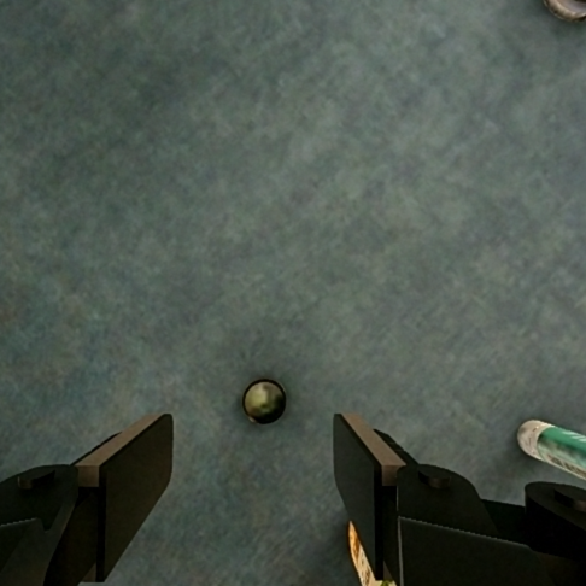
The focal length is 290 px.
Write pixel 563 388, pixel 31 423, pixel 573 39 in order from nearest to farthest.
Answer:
1. pixel 31 423
2. pixel 563 388
3. pixel 573 39

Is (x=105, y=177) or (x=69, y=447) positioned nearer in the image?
(x=69, y=447)

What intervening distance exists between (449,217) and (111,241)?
0.827 feet

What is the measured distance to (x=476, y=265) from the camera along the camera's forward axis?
23.0 cm

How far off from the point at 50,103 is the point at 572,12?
41.0 cm

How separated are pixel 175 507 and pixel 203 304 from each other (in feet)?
0.463

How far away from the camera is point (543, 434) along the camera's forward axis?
0.199m

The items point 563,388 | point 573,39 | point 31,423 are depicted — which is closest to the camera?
point 31,423

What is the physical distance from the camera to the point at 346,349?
0.214 meters

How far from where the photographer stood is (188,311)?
0.207 meters

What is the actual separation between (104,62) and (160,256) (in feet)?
0.526

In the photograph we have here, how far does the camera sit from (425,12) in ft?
0.837

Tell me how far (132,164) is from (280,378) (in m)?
0.194

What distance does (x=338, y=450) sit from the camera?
0.087 metres

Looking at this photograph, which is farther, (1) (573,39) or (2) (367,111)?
(1) (573,39)

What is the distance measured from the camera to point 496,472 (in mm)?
211

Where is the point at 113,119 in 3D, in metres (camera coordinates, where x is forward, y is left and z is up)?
(0.221, 0.138, 0.131)

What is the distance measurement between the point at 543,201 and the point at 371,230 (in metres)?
0.133

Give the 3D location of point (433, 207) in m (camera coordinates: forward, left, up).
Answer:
(0.234, -0.104, 0.062)

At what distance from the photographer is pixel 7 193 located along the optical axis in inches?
8.14

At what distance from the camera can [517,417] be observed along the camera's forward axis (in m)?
0.218

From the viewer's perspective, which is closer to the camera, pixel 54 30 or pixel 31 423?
pixel 31 423

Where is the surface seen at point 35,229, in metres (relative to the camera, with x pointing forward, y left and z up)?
(0.205, 0.191, 0.046)
